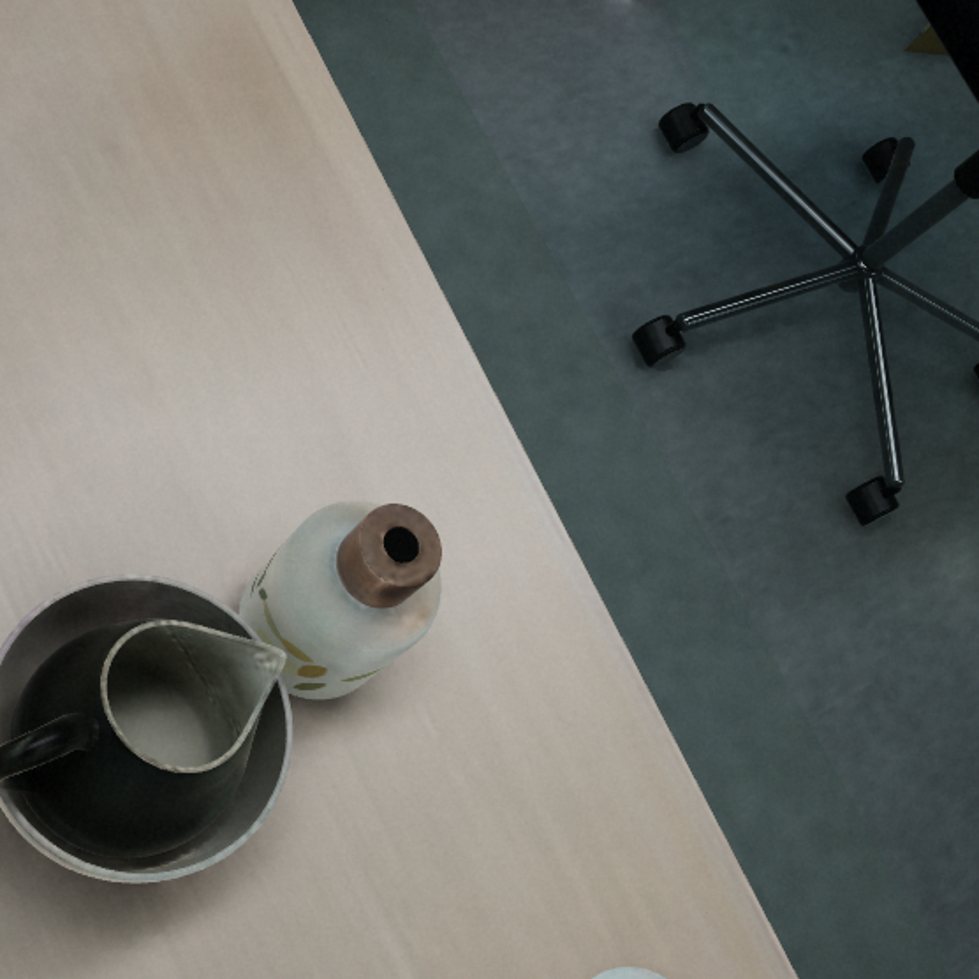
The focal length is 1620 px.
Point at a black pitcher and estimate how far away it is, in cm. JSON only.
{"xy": [168, 754], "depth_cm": 64.3}
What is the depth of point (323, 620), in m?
0.635
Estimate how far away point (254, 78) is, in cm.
81.2
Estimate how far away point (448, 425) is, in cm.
78.5
